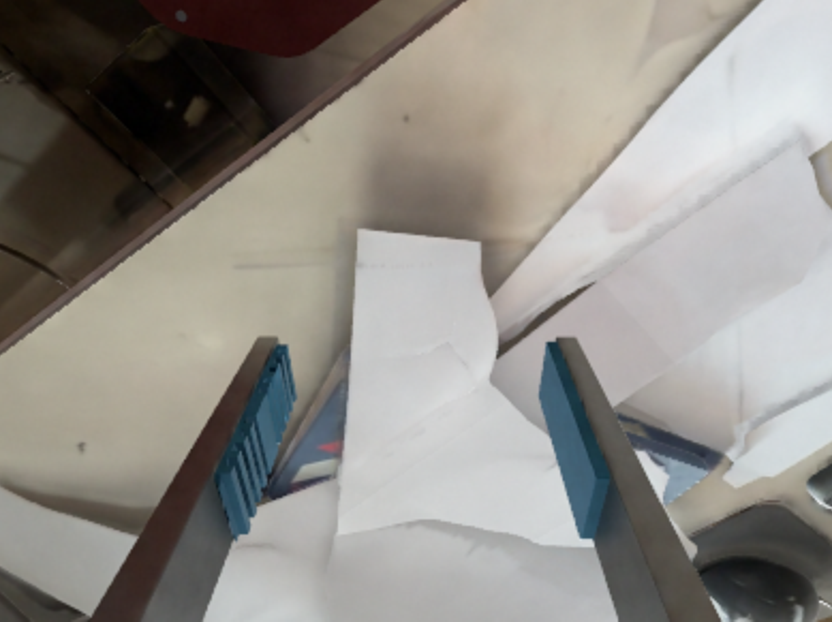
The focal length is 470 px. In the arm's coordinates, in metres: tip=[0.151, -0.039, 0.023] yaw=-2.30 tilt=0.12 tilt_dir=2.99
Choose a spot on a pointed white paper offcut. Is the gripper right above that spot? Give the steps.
Pointed white paper offcut: at (796, 22)
Spot straight below the gripper: (413, 301)
Offset right in the image ≈ 0.112 m
Offset up in the image ≈ 0.086 m
Image right, in the arm's axes = (cos(yaw), sin(yaw)) = (cos(-2.30), sin(-2.30)) = (-0.666, -0.746)
Image up, in the arm's axes = (-sin(yaw), cos(yaw)) = (0.746, -0.666)
Move = offset right × image right + offset up × image up = 0.112 × (-0.666, -0.746) + 0.086 × (0.746, -0.666) = (-0.010, -0.141) m
Goal = tip + move = (0.151, -0.039) + (-0.010, -0.141) = (0.141, -0.180) m
Distance to move = √((-0.010)² + (-0.141)²) = 0.141 m
Lined up (within 0.02 m)? 0.141 ≥ 0.02, so no
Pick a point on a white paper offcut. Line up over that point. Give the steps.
White paper offcut: at (418, 402)
Spot straight below the gripper: (413, 301)
Offset right in the image ≈ 0.001 m
Offset up in the image ≈ -0.050 m
Image right, in the arm's axes = (cos(yaw), sin(yaw)) = (cos(-2.30), sin(-2.30)) = (-0.666, -0.746)
Image up, in the arm's axes = (-sin(yaw), cos(yaw)) = (0.746, -0.666)
Move = offset right × image right + offset up × image up = 0.001 × (-0.666, -0.746) + (-0.050) × (0.746, -0.666) = (-0.038, 0.033) m
Goal = tip + move = (0.151, -0.039) + (-0.038, 0.033) = (0.113, -0.006) m
Distance to move = √((-0.038)² + 0.033²) = 0.050 m
Lined up before the move (within 0.02 m)? 0.050 ≥ 0.02, so no
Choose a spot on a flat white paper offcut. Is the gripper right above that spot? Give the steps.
Flat white paper offcut: at (753, 358)
Spot straight below the gripper: (413, 301)
Offset right in the image ≈ 0.152 m
Offset up in the image ≈ -0.048 m
Image right, in the arm's axes = (cos(yaw), sin(yaw)) = (cos(-2.30), sin(-2.30)) = (-0.666, -0.746)
Image up, in the arm's axes = (-sin(yaw), cos(yaw)) = (0.746, -0.666)
Move = offset right × image right + offset up × image up = 0.152 × (-0.666, -0.746) + (-0.048) × (0.746, -0.666) = (-0.137, -0.081) m
Goal = tip + move = (0.151, -0.039) + (-0.137, -0.081) = (0.014, -0.120) m
Distance to move = √((-0.137)² + (-0.081)²) = 0.159 m
Lined up (within 0.02 m)? 0.159 ≥ 0.02, so no
